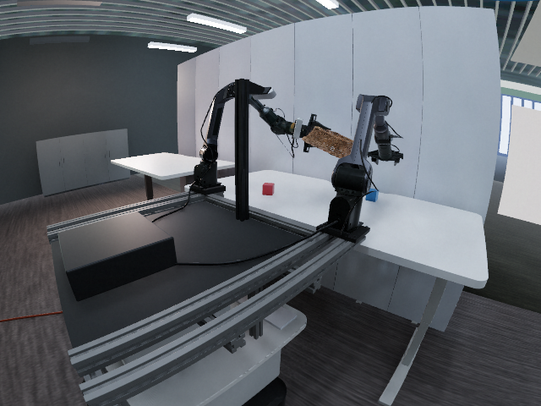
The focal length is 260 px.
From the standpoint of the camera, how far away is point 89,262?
1.283ft

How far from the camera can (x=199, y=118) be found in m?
2.352

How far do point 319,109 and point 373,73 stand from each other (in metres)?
0.401

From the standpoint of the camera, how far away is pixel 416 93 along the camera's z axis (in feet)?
3.525

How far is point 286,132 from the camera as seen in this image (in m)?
1.081

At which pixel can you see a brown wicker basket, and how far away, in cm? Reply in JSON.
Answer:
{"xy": [344, 145], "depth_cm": 89.1}

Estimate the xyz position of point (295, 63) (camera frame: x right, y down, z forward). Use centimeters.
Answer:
(15.9, -89.3, 149.1)

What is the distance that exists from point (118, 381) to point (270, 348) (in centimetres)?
52.7

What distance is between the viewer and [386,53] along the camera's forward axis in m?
1.116

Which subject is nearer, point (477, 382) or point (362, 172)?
point (362, 172)

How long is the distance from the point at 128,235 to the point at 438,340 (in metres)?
1.592

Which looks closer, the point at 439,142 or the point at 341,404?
the point at 341,404

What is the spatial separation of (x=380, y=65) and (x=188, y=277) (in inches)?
52.36

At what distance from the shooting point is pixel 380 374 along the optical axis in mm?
991

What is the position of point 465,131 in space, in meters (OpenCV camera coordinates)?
(0.918, -0.337, 0.954)

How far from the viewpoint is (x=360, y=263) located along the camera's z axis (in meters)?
1.507

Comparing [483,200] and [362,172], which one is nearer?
[362,172]

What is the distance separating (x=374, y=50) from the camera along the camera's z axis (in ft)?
3.787
